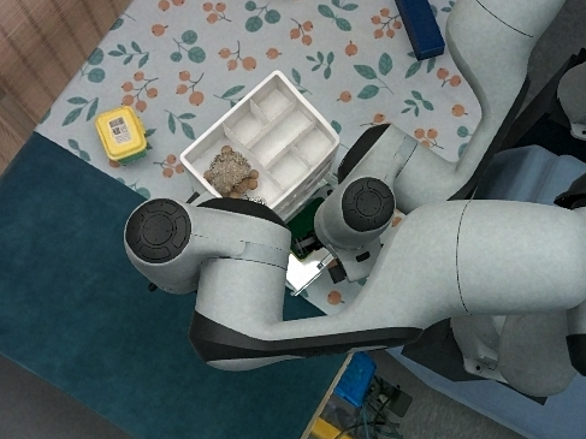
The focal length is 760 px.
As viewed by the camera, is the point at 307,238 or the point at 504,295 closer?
the point at 504,295

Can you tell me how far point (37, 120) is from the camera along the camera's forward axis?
1980mm

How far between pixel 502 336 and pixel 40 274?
2.698 ft

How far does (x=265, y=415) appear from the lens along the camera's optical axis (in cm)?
133.7

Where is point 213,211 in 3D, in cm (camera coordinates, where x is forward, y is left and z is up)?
(81.9, 8.5, 0.9)

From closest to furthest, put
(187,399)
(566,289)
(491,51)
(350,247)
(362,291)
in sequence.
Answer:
(566,289), (362,291), (491,51), (350,247), (187,399)

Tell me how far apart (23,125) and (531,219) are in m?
1.562

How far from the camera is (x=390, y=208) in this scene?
978 millimetres

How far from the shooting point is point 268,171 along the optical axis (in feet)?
4.055

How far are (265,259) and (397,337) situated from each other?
172mm

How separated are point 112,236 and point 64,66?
705mm

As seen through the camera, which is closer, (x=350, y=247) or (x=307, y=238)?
(x=350, y=247)

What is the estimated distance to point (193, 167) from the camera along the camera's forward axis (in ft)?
3.878

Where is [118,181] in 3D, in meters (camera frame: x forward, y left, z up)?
(1.426, 0.326, 0.072)

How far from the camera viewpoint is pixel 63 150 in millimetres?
1437

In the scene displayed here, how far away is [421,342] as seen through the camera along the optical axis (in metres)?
1.562

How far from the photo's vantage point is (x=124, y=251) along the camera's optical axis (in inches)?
54.97

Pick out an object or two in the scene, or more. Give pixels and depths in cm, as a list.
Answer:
- tray insert (278, 119): 124.0 cm
- brown plush toy keychain (222, 178): 119.0 cm
